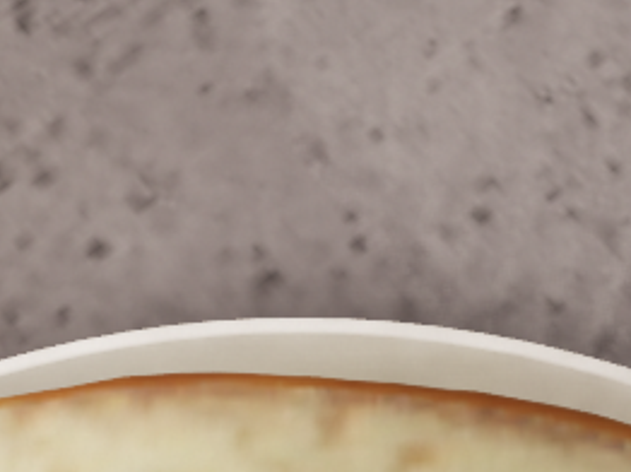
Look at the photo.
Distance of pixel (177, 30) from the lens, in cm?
14.9 cm.
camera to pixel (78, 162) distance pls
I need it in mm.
144 mm.
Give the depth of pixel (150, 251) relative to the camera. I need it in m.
0.140 m.
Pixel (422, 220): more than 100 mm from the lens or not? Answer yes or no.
Yes.
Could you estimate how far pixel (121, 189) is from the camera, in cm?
14.3 cm.
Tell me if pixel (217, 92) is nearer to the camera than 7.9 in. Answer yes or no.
Yes.
